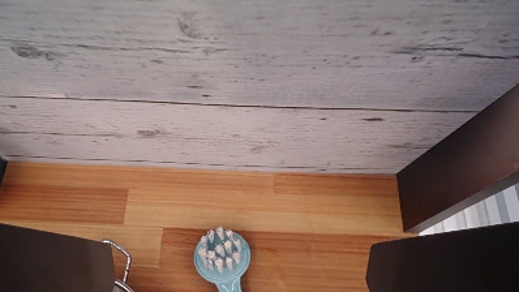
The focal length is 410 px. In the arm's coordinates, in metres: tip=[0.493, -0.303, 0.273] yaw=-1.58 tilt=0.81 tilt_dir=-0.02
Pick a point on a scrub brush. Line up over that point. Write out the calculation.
Scrub brush: at (219, 266)
Where the gripper would land: (226, 288)
Gap right in the image ~ -0.005 m
Gap up in the image ~ 0.013 m
Image right, in the arm's axes = (cos(yaw), sin(yaw)) = (cos(-1.58), sin(-1.58)) = (-0.009, -1.000)
Image up, in the arm's axes = (-sin(yaw), cos(yaw)) = (1.000, -0.009)
Move = gap right * image right + gap up * image up = -0.005 * (-0.009, -1.000) + 0.013 * (1.000, -0.009) = (0.013, 0.005) m
New position = tip + move = (0.493, -0.303) + (0.013, 0.005) = (0.506, -0.298) m
Distance to move = sqrt(0.013**2 + 0.005**2) = 0.014 m
Lined up to begin with (within 0.02 m)? 0.014 < 0.02, so yes
